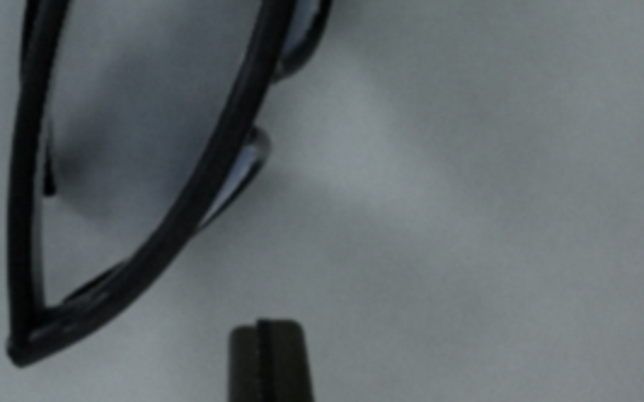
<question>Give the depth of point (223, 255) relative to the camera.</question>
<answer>22.4 cm.</answer>
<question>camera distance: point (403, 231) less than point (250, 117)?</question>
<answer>No.</answer>
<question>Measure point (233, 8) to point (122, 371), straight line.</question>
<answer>9.1 cm.</answer>
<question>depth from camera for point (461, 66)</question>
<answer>21.5 cm.</answer>
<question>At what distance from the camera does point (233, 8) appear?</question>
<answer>20.7 cm.</answer>
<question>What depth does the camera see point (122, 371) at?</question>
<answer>23.2 cm.</answer>
